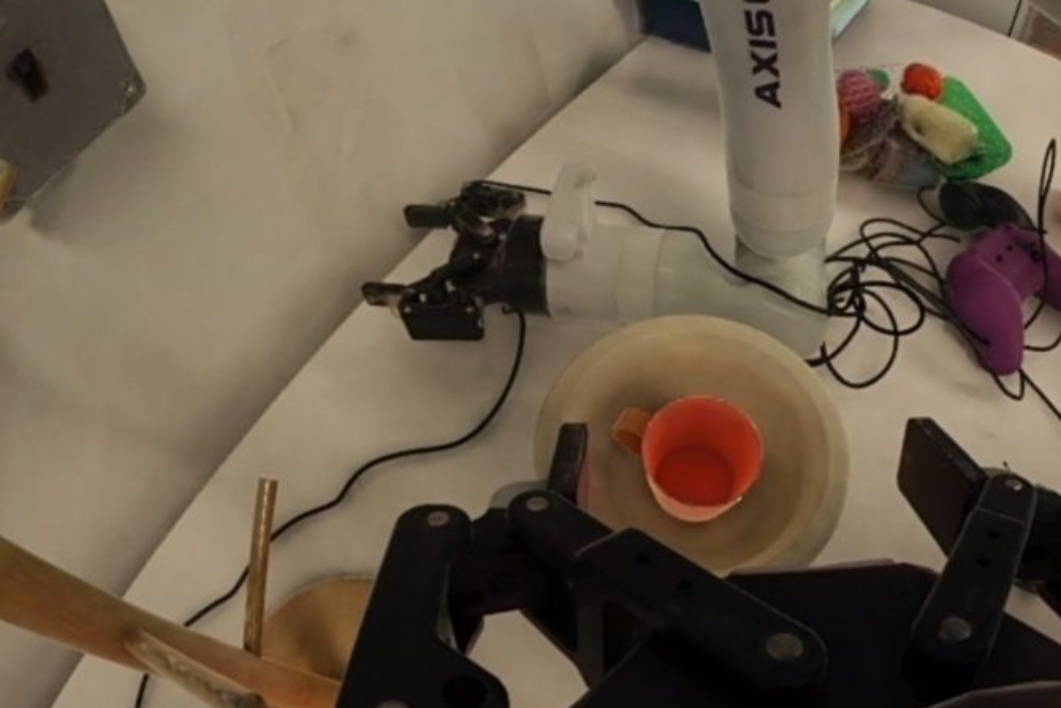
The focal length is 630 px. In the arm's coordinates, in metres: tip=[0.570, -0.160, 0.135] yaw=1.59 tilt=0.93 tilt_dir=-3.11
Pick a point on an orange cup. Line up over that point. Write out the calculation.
Orange cup: pixel (684, 434)
Spot straight below the gripper: (697, 571)
Error right in the picture ≈ -0.004 m
Error up in the picture ≈ 0.073 m
Picture right, in the arm's axes = (cos(yaw), sin(yaw)) = (cos(1.59), sin(1.59)) = (-0.019, 1.000)
Picture up, in the arm's axes = (-sin(yaw), cos(yaw)) = (-1.000, -0.019)
Move = error right × picture right + error up × picture up = -0.004 × (-0.019, 1.000) + 0.073 × (-1.000, -0.019) = (-0.073, -0.005) m
New position = tip + move = (0.570, -0.160) + (-0.073, -0.005) = (0.497, -0.165) m
Length of the move = √((-0.073)² + (-0.005)²) = 0.073 m
Lined up before moving (within 0.02 m)? 0.073 ≥ 0.02, so no
